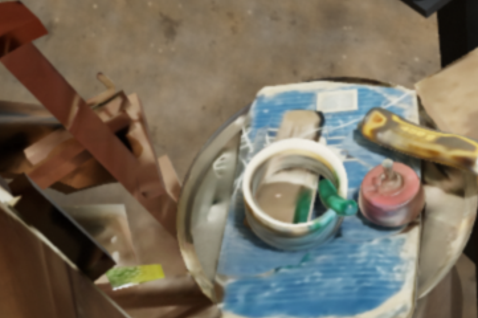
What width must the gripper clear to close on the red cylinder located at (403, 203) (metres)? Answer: 0.062 meters
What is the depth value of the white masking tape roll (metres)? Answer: 0.716 meters
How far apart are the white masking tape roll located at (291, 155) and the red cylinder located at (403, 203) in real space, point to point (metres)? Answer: 0.122 meters
